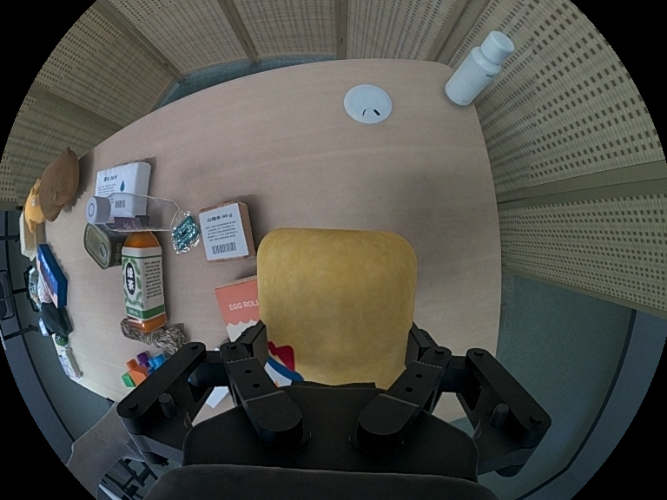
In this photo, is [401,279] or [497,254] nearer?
[401,279]

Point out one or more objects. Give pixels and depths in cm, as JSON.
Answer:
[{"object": "brown snack pack", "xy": [233, 238], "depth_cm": 29.2}, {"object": "pale blue bottle", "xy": [465, 80], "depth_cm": 24.2}, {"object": "clear water bottle", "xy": [164, 212], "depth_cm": 28.7}, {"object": "orange tea bottle", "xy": [141, 305], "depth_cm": 28.5}, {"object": "brown plush toy", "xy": [72, 189], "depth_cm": 29.2}]

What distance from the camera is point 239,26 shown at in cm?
70.6

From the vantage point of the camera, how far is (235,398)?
0.073 meters

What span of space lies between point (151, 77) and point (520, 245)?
2011 millimetres

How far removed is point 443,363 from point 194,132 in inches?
17.59

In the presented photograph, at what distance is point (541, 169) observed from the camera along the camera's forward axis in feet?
1.388

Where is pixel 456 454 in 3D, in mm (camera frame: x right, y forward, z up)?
(31, 38, -52)

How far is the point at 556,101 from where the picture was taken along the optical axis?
0.841 feet

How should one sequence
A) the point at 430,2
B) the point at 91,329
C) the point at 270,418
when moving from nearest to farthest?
1. the point at 270,418
2. the point at 430,2
3. the point at 91,329

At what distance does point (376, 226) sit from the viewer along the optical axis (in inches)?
12.85

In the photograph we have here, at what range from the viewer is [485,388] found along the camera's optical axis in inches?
2.60

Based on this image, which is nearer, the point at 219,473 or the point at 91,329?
the point at 219,473

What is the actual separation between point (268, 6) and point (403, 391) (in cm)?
123.3

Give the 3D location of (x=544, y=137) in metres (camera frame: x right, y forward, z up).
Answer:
(0.489, 0.351, 0.261)

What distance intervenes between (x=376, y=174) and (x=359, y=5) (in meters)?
0.790

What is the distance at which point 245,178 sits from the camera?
1.071 ft

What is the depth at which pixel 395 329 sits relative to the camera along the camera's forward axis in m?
0.112
